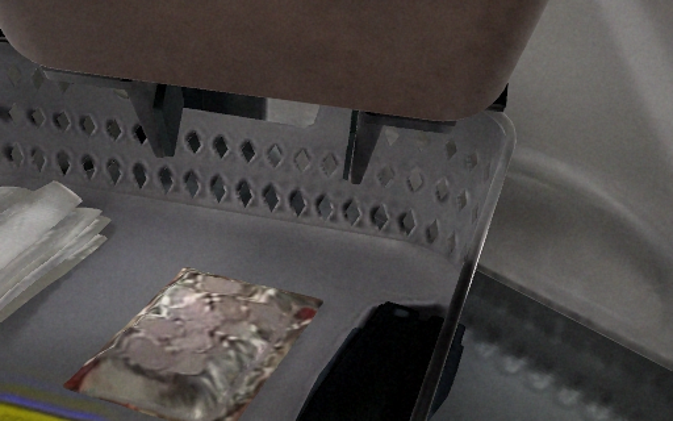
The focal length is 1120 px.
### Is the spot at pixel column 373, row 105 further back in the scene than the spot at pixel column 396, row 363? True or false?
False.

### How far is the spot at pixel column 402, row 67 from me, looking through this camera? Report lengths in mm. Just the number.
280

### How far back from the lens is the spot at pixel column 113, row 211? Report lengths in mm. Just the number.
486

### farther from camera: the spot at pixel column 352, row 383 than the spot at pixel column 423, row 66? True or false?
True.

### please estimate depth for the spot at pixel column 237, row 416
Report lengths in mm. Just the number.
365

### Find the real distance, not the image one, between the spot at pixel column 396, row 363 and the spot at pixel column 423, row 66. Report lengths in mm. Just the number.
124

